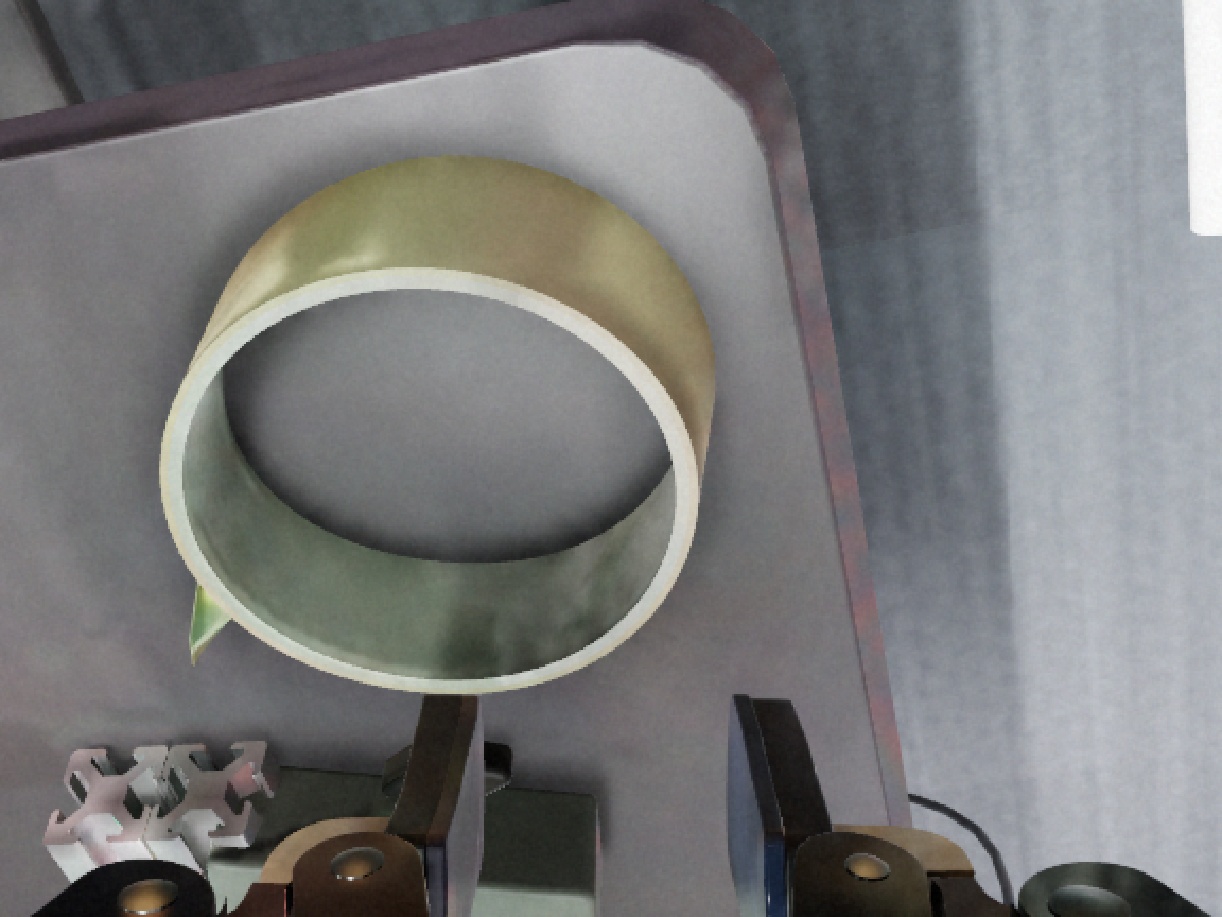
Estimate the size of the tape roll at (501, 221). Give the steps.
Physical size ≈ 7.7 cm
Edge pixels: (178, 389), (706, 457)
Apparent size = sqrt((706 - 178)^2 + (457 - 389)^2) = 532 px
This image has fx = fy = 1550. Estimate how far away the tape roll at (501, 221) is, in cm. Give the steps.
Depth = focal length * physical size / apparent size = 1550 * 7.7 / 532 = 22.4 cm
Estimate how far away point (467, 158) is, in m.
0.225
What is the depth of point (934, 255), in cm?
119.9
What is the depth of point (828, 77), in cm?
111.1
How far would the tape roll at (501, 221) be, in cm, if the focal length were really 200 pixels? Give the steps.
Depth = focal length * physical size / apparent size = 200 * 7.7 / 532 = 2.9 cm
